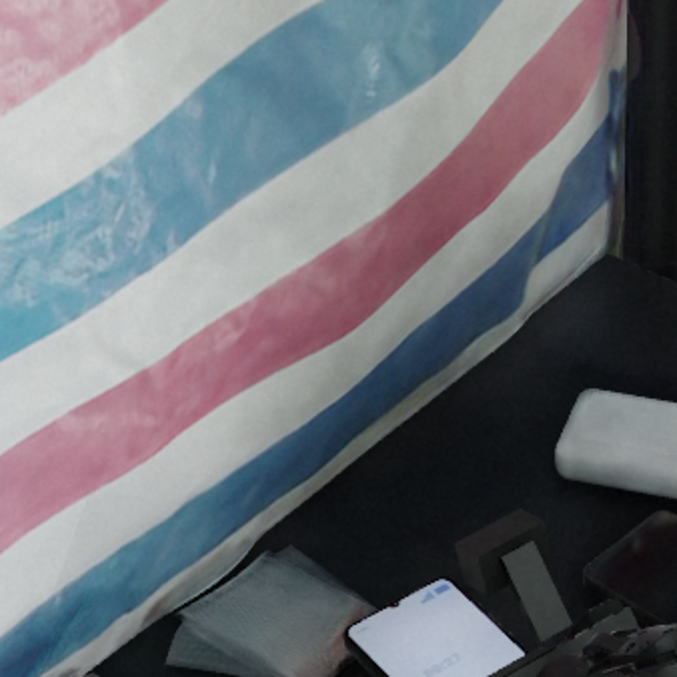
camera-nearest of the spot at <149, 185> and the spot at <381, 425>: The spot at <149, 185>
camera-nearest of the spot at <485, 323> and the spot at <155, 135>: The spot at <155, 135>
camera-to-spot at <455, 603> distance: 1.63 meters
depth reading for the spot at <263, 219>: 1.57 meters
